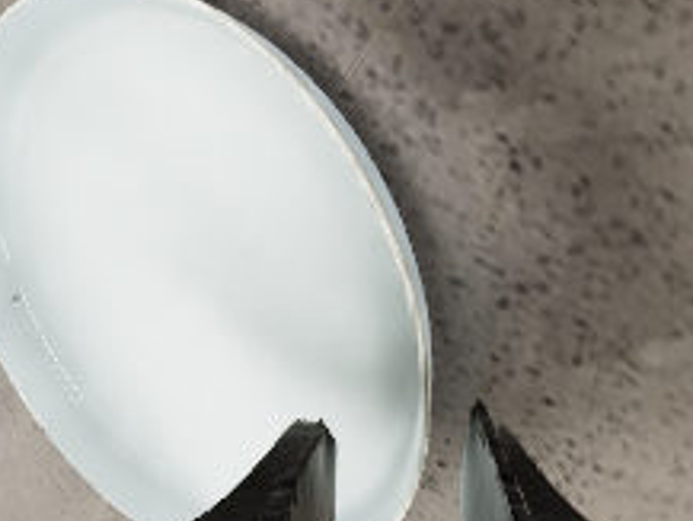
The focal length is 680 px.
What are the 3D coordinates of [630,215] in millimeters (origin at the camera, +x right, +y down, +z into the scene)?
(49, -9, 111)

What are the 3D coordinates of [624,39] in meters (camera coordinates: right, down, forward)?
(0.045, -0.037, 0.101)

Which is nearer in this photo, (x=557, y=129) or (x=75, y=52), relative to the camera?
(x=557, y=129)

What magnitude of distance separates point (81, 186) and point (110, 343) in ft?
0.168

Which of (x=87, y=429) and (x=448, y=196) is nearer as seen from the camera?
(x=448, y=196)

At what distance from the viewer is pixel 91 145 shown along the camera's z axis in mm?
174

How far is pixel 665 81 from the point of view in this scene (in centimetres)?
10.0

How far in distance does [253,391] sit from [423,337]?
7.1cm

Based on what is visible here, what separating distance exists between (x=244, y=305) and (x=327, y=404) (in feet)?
0.103

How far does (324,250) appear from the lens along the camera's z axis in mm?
146

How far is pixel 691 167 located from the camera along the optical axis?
0.103m

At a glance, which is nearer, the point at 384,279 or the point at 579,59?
the point at 579,59

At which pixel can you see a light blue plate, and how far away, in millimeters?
(142,266), 180 millimeters

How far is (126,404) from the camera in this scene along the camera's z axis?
212mm

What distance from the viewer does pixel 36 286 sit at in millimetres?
215

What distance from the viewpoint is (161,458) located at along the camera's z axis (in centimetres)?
21.4

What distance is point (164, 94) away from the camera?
15.3 centimetres
